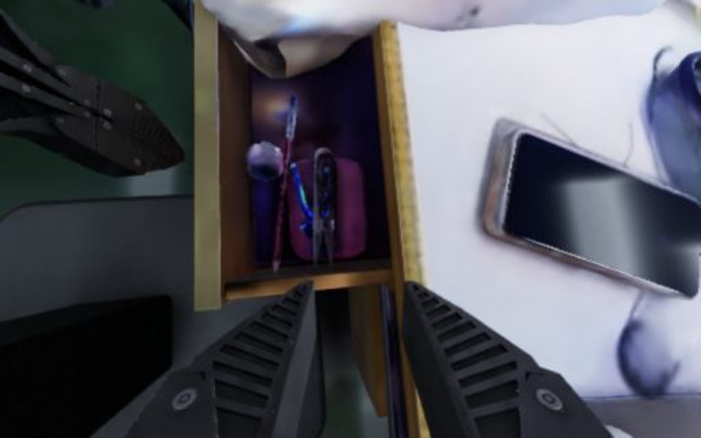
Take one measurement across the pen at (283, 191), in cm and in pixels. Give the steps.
True size ≈ 19.7 cm
Edge pixels: (275, 270), (294, 95)
Size in pixels = √((294 - 275)² + (270 - 95)²) = 176 px
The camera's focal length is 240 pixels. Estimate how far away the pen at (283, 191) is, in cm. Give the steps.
Depth = focal length × true size / size in pixels = 240 × 19.7 / 176 = 26.9 cm
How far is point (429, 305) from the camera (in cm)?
8.6
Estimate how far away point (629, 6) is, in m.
0.209
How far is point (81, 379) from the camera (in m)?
0.297
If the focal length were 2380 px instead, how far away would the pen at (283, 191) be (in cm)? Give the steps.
Depth = focal length × true size / size in pixels = 2380 × 19.7 / 176 = 266.4 cm
